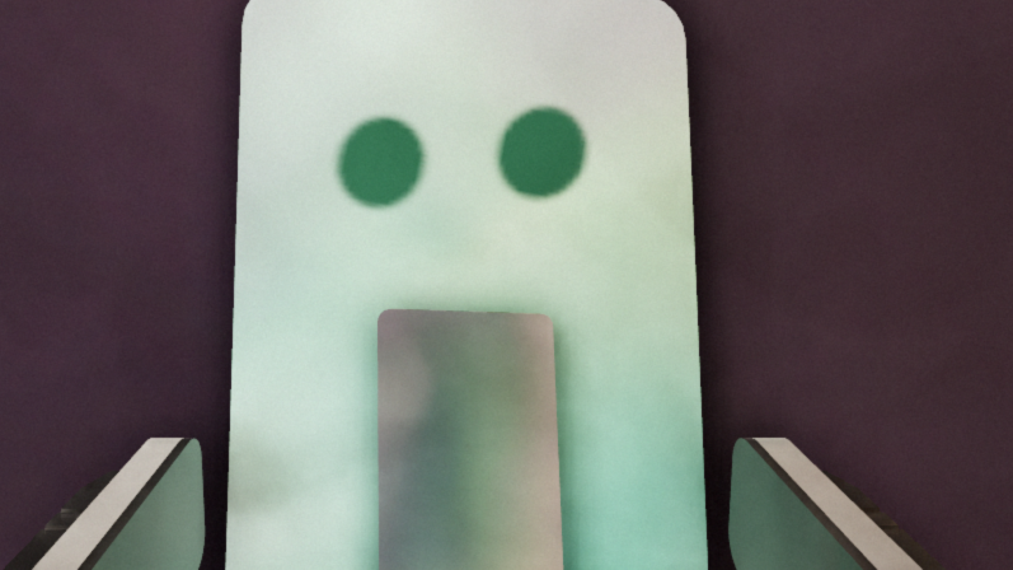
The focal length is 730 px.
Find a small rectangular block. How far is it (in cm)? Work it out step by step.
Position in the image: (498, 480)
Opposite edges: (377, 439), (557, 439)
Apparent size = 557 - 377 = 180 px
Actual size ≈ 3.0 cm
Distance = focal length × actual size / apparent size = 730 × 3.0 / 180 = 12.2 cm
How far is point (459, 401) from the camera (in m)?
0.12
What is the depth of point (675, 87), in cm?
13.3
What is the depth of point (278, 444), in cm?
12.5
